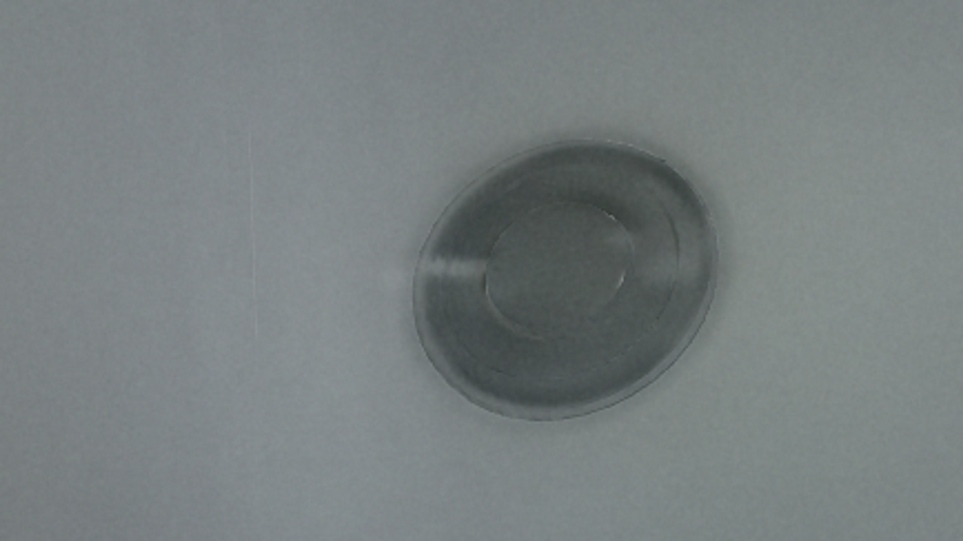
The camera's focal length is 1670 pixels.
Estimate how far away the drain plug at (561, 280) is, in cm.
36.4
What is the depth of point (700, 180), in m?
0.37
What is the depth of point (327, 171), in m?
0.39
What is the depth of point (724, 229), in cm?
36.3
